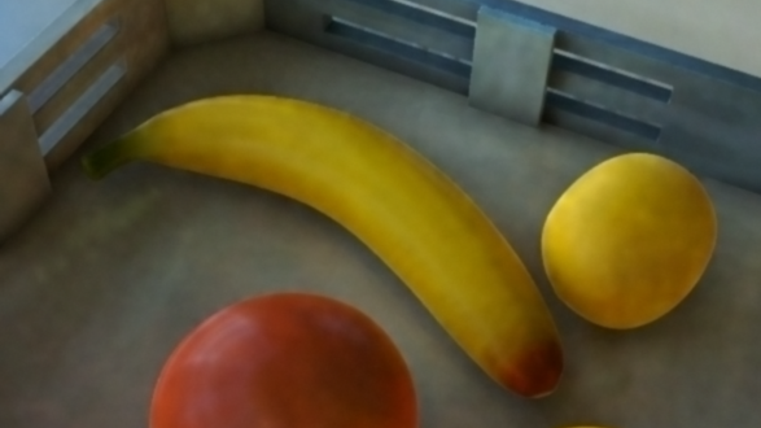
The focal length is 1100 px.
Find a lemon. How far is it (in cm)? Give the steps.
Pixel: (665, 244)
Edges: (566, 303), (693, 175)
Span in the image = √((693 - 566)² + (303 - 175)²) = 180 px
True span ≈ 5.9 cm
Distance = focal length · true span / span in the image = 1100 · 5.9 / 180 = 36.1 cm
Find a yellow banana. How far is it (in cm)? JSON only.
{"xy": [213, 140], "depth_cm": 38.5}
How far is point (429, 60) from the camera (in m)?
0.454
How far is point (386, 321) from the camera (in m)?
0.372
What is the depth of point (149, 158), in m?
0.394
